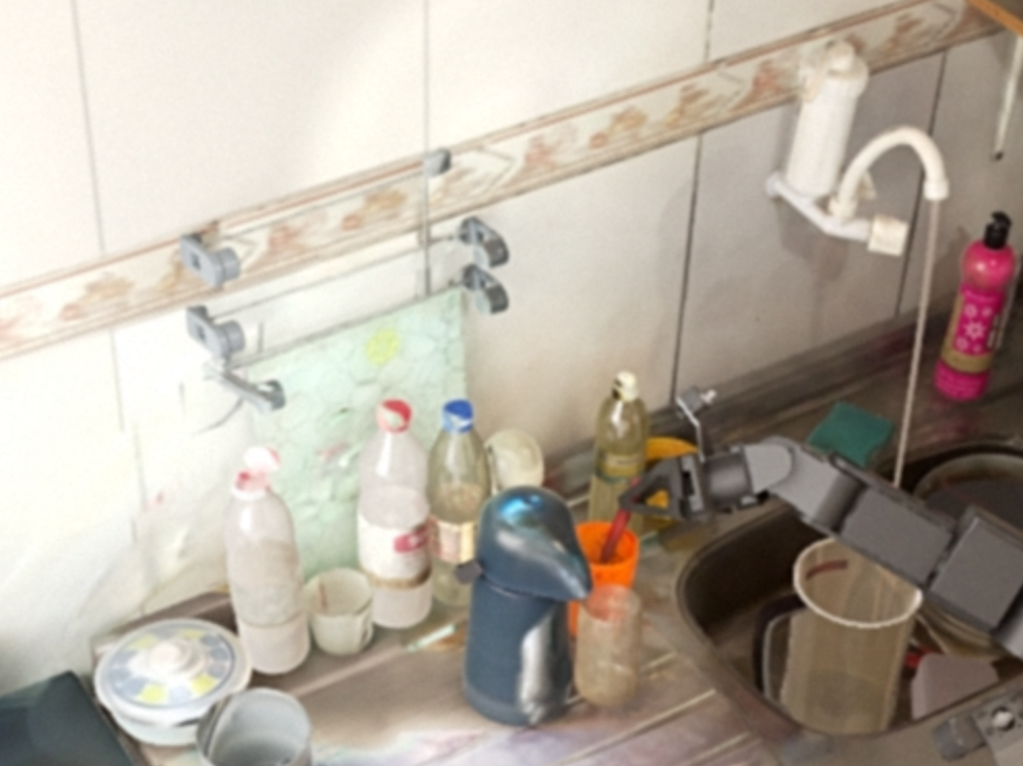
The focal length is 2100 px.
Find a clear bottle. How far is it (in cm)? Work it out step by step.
Location: (399, 535)
Edge pixels: (358, 527), (429, 527)
Size in the image = 429 - 358 = 71 px
Real size: about 7.7 cm
Depth = focal length * real size / size in the image = 2100 * 7.7 / 71 = 227.7 cm
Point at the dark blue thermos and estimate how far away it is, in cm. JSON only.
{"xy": [530, 556], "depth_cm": 206.8}
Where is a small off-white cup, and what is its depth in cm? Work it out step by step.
Location: (337, 605)
Edge pixels: (338, 568), (338, 654)
Size in the image = 654 - 568 = 86 px
Real size: about 9.5 cm
Depth = focal length * real size / size in the image = 2100 * 9.5 / 86 = 232.0 cm
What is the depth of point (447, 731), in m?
2.20
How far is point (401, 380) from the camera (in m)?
2.24
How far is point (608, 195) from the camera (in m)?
2.27
